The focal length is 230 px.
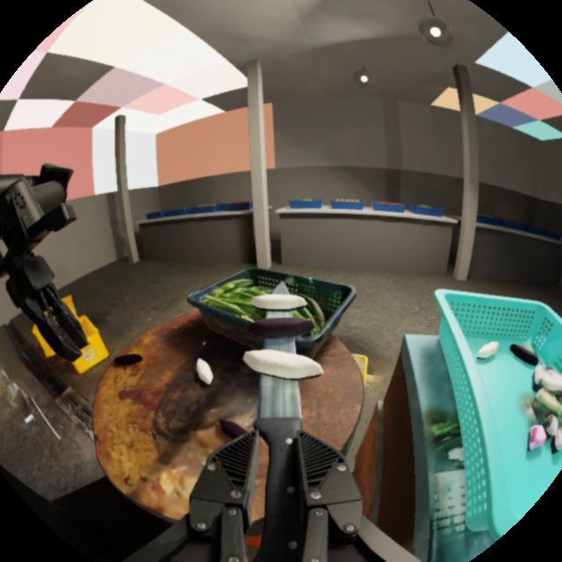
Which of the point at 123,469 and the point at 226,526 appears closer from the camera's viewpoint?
the point at 226,526

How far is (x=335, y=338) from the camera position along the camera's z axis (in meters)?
0.51

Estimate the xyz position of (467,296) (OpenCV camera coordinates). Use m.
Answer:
(0.353, 0.029, 0.341)

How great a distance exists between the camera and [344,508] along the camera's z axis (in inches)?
2.34

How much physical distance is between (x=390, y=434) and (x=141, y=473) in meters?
0.42

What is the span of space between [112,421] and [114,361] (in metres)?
0.17

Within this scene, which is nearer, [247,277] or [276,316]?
[276,316]

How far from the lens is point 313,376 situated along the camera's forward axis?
0.619 feet

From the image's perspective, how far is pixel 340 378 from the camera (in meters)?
0.39

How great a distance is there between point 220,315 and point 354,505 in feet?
1.40

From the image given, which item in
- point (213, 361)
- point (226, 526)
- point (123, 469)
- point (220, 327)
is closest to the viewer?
point (226, 526)

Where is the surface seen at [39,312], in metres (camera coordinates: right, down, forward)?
(-0.343, 0.044, 0.200)

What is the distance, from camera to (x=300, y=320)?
25.0 cm

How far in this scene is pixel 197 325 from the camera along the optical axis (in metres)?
0.58

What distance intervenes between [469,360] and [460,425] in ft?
0.30

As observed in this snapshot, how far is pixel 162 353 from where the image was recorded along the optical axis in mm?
470

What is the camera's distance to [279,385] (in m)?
0.19
